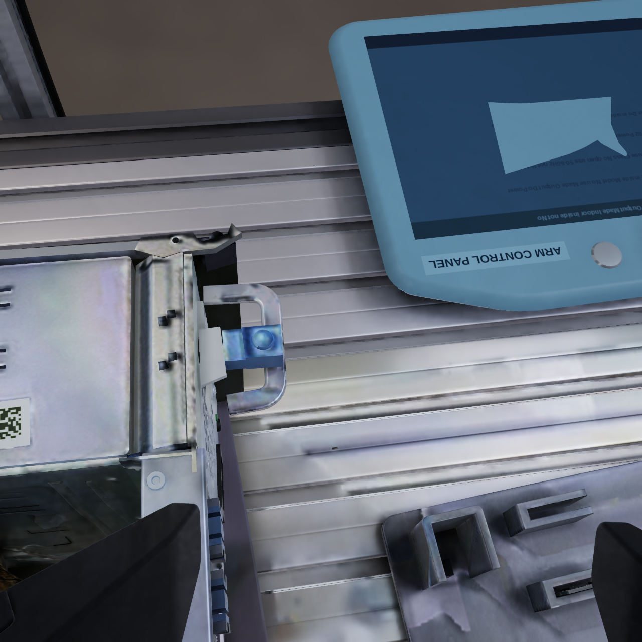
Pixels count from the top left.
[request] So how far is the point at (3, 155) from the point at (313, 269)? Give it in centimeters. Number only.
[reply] 20.6
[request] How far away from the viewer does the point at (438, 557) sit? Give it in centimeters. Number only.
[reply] 31.4
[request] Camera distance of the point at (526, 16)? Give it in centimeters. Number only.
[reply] 48.8
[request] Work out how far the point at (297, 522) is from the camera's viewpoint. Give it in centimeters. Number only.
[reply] 36.1
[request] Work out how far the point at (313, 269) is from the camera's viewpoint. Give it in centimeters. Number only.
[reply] 42.7
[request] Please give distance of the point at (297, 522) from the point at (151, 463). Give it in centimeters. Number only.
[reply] 18.0
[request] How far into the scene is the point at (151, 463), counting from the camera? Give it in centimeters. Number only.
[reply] 19.5
